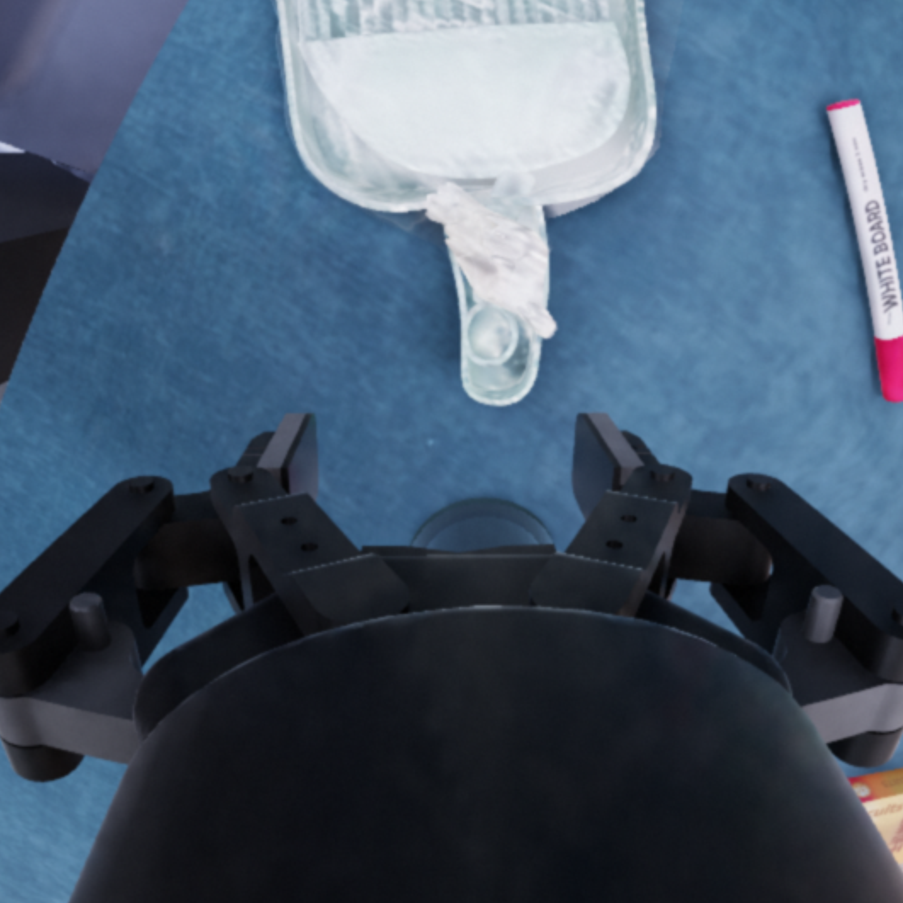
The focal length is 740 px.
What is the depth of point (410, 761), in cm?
3.8
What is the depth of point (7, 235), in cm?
44.5
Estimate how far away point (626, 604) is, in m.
0.084
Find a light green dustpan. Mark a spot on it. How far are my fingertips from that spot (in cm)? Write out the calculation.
Where the fingertips would meet: at (446, 451), depth ≈ 18.2 cm
Light green dustpan: at (497, 113), depth ≈ 26.4 cm
Ahead = object depth - fingertip depth = 26.4 - 18.2 = 8.2 cm
Right of the fingertips ≈ 2.2 cm
Down from the fingertips ≈ -11.3 cm
Straight-line distance = sqrt(ahead^2 + right^2 + down^2) = sqrt(8.2^2 + 2.2^2 + (-11.3)^2) = 14.1 cm
